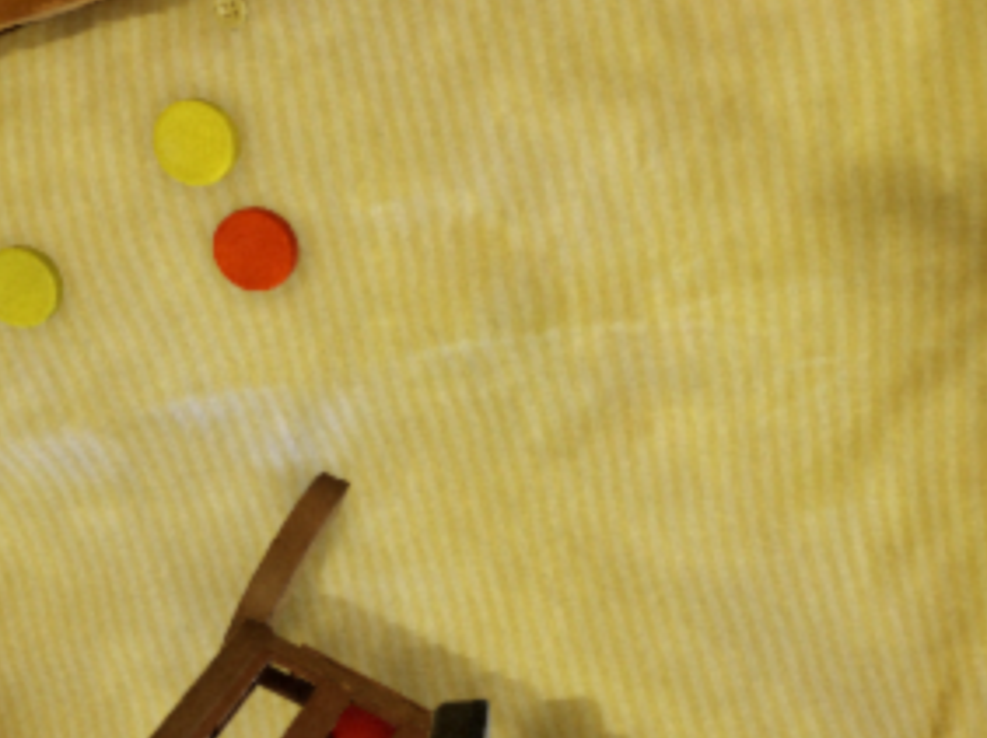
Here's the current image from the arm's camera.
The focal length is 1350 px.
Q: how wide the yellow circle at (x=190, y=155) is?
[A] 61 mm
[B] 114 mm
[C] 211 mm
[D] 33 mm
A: D
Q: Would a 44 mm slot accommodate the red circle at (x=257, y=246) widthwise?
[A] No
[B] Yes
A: B
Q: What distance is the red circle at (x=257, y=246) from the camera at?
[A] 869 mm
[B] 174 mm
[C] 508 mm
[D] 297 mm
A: C
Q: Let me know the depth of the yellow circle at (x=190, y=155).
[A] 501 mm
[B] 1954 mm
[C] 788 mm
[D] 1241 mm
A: A
